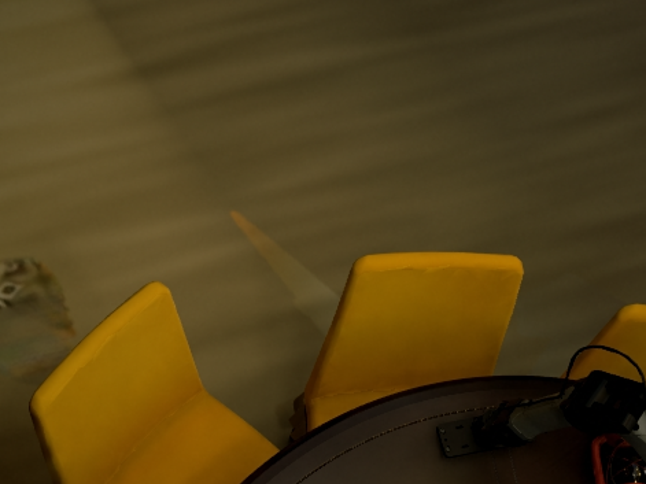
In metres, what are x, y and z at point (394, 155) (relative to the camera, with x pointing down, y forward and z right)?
(-0.266, 3.461, 0.219)

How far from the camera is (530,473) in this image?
2.271 meters

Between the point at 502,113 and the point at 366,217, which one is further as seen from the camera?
the point at 502,113

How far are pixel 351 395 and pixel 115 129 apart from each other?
121.7cm

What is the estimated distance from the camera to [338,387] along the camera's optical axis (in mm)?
2550

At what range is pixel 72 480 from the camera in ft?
7.263

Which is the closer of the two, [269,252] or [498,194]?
[269,252]

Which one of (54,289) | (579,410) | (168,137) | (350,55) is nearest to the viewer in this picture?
(579,410)

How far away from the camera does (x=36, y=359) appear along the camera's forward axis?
2.947 meters

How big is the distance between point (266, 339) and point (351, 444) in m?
0.921

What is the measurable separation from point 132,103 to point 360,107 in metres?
0.710

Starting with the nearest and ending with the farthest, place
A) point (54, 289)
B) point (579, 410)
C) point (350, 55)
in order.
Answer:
point (579, 410) < point (54, 289) < point (350, 55)

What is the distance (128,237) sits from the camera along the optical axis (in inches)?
124.41

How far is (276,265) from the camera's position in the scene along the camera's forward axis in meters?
3.215

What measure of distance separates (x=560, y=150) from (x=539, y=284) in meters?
0.490

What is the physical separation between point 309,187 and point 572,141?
0.889m

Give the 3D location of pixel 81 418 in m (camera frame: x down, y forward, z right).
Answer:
(0.345, 2.143, -0.471)

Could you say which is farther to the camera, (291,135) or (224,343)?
(291,135)

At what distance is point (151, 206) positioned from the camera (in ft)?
10.561

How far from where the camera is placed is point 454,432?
225.6 cm

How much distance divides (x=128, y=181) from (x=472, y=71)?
119.5 cm

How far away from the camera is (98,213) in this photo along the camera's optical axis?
3175 mm

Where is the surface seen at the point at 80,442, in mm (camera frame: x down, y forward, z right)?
(397, 2179, -481)
